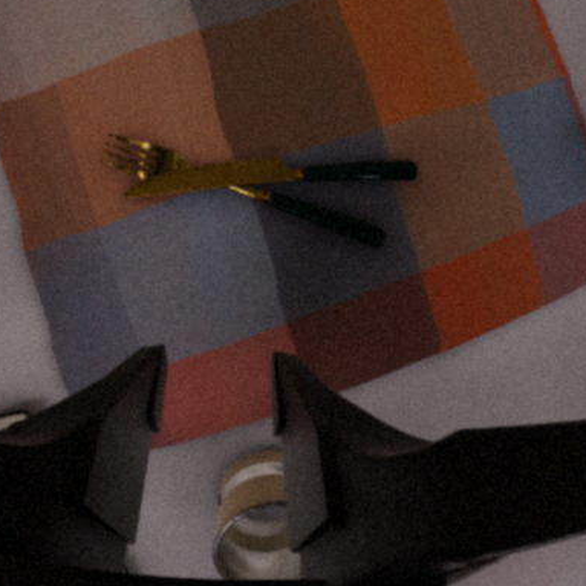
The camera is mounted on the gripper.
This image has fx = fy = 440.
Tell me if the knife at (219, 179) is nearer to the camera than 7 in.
No.
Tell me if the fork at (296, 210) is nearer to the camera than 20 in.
Yes.
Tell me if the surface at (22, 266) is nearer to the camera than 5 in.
No.
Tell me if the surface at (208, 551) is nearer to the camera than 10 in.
No.
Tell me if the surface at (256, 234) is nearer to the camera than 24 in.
Yes.
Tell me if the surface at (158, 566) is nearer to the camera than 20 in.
Yes.
